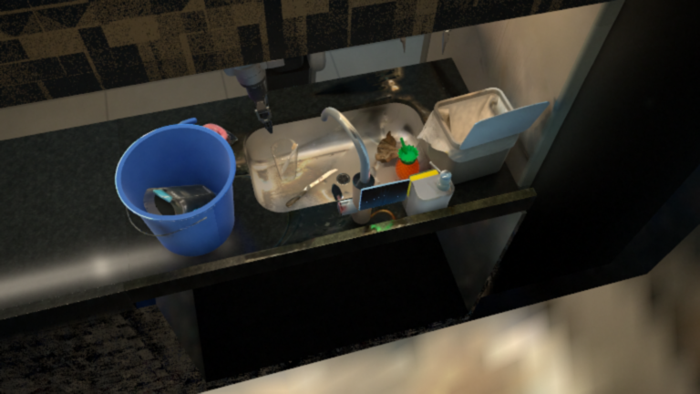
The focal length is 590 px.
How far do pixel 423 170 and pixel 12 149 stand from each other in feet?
4.10

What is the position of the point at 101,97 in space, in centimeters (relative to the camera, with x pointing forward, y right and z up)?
(303.6, -127.6, 51.3)

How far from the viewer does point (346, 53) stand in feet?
10.69

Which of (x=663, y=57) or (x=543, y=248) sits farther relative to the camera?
(x=543, y=248)

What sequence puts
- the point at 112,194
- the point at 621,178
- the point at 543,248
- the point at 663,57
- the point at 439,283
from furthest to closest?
the point at 439,283, the point at 543,248, the point at 621,178, the point at 112,194, the point at 663,57

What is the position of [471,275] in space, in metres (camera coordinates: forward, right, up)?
(2.227, 0.459, -0.297)

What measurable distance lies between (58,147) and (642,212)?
1.99 metres

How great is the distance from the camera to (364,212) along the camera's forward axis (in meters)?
1.59

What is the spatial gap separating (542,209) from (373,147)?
0.59 m

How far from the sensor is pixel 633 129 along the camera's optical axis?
64.48 inches

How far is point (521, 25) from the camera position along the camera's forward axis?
1514mm

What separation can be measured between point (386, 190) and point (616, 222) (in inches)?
47.96

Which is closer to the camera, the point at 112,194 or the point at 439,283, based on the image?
the point at 112,194

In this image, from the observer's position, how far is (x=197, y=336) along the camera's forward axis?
220.4cm

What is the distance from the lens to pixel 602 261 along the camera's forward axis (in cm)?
251.9

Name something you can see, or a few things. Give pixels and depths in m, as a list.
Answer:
- blue bucket [209,156]: 1.556 m
- grey soap dispenser [427,191]: 1.535 m
- grey trash bin [524,115]: 1.459 m
- clear drinking glass [279,150]: 1.844 m
- tap spout [351,128]: 1.412 m
- dark rectangular panel [368,194]: 1.380 m

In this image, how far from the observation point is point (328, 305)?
2.35 meters

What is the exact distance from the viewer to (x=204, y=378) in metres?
2.16
